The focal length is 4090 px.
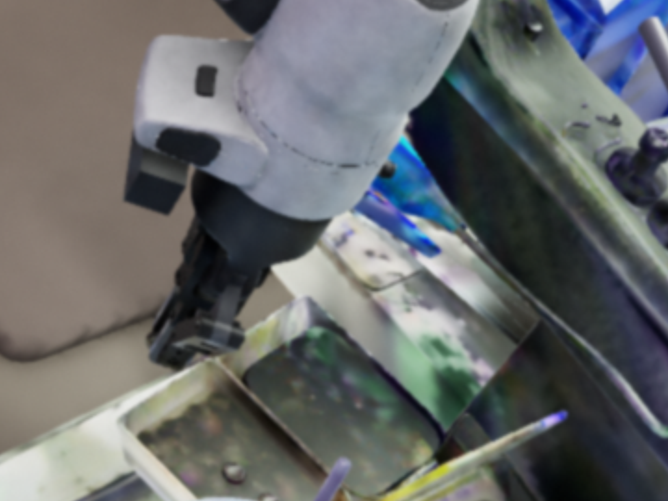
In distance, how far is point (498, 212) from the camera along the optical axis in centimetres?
224.9

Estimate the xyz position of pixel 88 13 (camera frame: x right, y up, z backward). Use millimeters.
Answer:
(-165, 159, -2745)

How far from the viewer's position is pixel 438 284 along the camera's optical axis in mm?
2376

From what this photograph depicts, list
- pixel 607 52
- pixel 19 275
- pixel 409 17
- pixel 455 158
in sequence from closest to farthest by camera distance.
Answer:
pixel 409 17 → pixel 455 158 → pixel 19 275 → pixel 607 52

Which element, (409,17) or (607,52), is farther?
(607,52)

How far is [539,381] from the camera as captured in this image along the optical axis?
2261 millimetres

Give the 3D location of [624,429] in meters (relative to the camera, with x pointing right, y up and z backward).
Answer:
(0.158, -0.097, -2.228)

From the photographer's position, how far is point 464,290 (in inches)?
91.55

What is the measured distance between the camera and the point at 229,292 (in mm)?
2134

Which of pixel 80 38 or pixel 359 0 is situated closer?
pixel 359 0

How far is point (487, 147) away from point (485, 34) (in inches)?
2.46

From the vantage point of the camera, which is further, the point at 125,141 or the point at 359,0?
the point at 125,141

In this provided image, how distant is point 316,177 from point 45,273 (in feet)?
1.790

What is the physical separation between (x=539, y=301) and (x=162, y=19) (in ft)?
2.040

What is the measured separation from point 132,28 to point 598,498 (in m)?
0.640

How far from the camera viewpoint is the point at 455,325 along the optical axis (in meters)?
2.360

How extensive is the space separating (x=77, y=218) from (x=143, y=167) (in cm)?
55.4

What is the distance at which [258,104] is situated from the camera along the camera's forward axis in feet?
6.731

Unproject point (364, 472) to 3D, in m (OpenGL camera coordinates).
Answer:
(0.017, -0.123, -2.269)

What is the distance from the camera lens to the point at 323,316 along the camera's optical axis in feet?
7.660

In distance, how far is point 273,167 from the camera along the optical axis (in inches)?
81.20

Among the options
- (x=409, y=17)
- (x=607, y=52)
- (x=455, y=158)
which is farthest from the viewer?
(x=607, y=52)

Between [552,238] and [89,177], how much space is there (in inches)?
19.79
